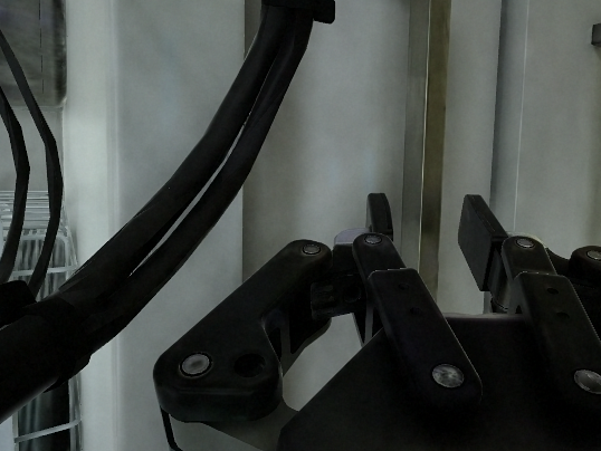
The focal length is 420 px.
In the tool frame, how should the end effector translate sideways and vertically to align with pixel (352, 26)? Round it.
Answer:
It's 1 inch left and 3 inches up in the gripper's frame.
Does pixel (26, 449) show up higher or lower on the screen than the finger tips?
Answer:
Pixel (26, 449) is lower in the camera image.
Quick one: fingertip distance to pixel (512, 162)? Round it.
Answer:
Around 4 inches to pixel (512, 162).
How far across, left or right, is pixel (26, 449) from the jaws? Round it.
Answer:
Just about 10 inches left.
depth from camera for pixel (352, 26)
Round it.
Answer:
It's about 7 inches away.
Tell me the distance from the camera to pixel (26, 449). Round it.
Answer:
12 inches, roughly.
